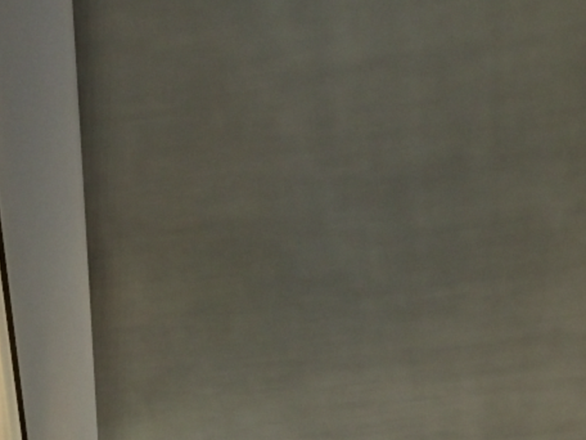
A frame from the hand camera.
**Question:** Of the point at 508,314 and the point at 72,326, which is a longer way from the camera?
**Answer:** The point at 508,314.

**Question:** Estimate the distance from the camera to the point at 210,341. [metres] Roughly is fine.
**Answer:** ~0.16 metres.

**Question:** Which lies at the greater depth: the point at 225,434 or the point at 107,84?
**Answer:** The point at 225,434.

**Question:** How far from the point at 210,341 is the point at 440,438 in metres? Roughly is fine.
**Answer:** ~0.04 metres.

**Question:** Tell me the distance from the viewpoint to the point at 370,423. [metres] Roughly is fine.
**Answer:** ~0.18 metres.

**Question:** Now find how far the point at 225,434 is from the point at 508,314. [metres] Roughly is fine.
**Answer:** ~0.04 metres.

